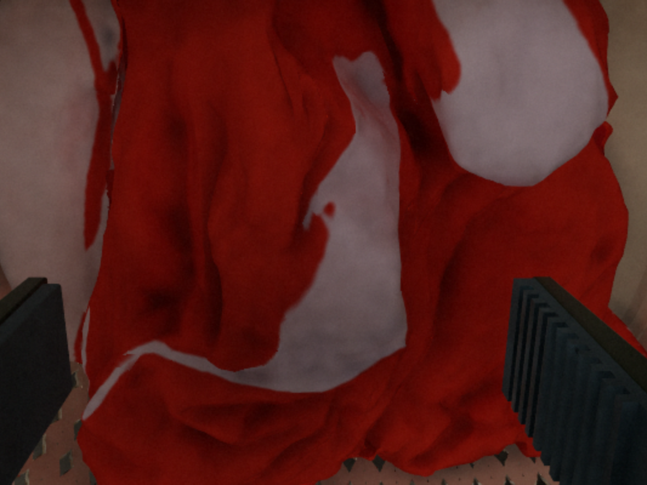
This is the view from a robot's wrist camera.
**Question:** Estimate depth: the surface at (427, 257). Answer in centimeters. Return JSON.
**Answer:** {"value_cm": 21.7}

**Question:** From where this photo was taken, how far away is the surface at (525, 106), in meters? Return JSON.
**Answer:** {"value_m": 0.132}

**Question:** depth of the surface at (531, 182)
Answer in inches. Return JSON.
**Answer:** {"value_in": 5.7}

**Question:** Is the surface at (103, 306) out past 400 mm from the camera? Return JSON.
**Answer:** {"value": false}

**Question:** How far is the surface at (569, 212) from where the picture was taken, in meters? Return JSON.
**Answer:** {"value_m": 0.228}

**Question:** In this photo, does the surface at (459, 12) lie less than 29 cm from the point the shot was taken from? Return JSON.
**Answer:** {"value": true}

